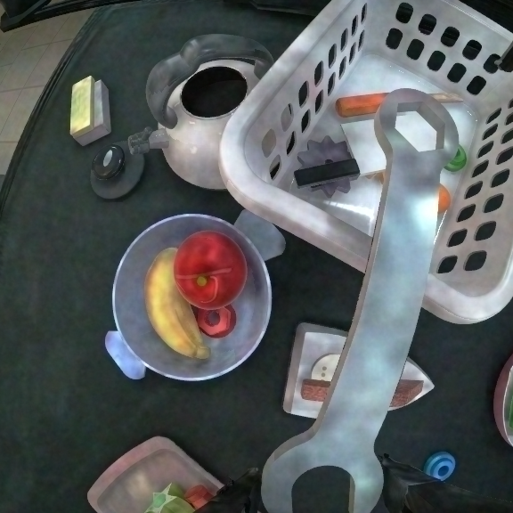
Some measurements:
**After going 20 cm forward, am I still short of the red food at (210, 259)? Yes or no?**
No.

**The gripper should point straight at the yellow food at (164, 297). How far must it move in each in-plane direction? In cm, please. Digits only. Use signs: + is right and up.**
-10.4, 3.6

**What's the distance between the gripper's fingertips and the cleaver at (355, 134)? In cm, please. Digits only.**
24.6

